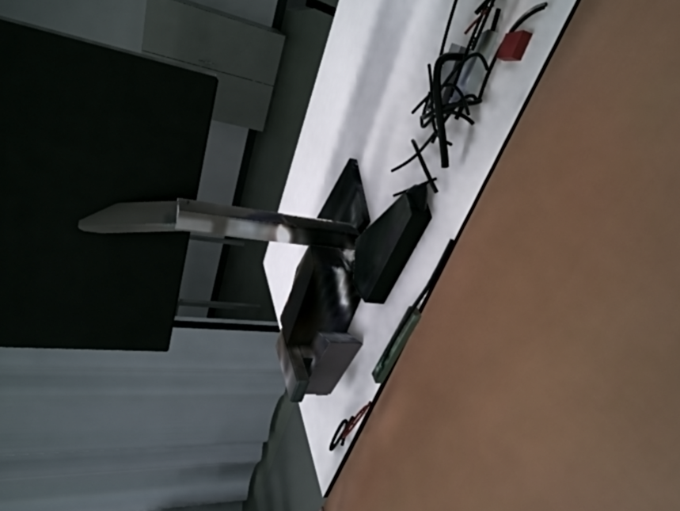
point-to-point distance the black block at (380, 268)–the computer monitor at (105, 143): 43.1 cm
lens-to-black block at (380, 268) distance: 69.0 cm
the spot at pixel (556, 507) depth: 41.4 cm
